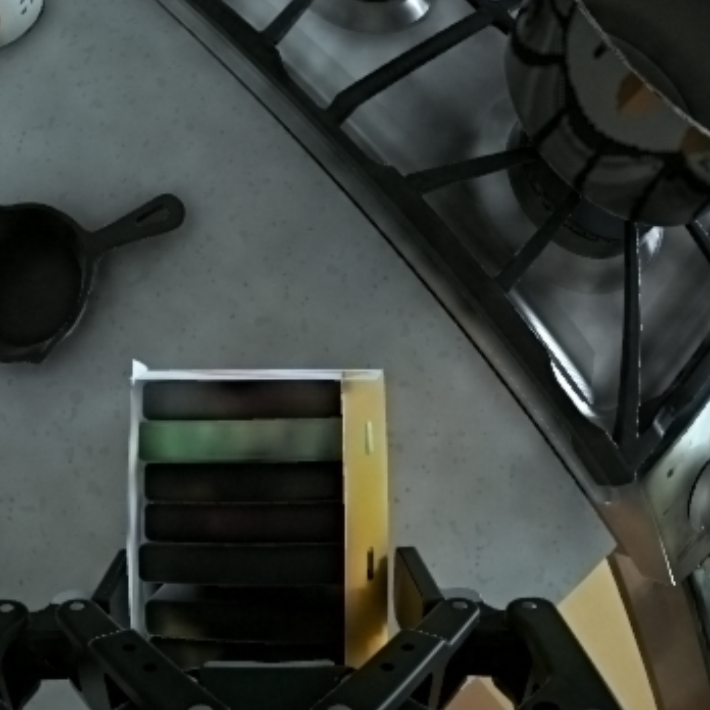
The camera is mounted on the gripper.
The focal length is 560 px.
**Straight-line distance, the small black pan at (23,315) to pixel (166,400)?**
7 in

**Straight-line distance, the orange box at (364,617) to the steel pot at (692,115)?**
14 in

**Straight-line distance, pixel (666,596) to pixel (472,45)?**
21 in

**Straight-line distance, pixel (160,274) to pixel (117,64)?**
6 in

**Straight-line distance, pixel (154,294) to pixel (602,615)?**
53 in

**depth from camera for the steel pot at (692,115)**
12 in

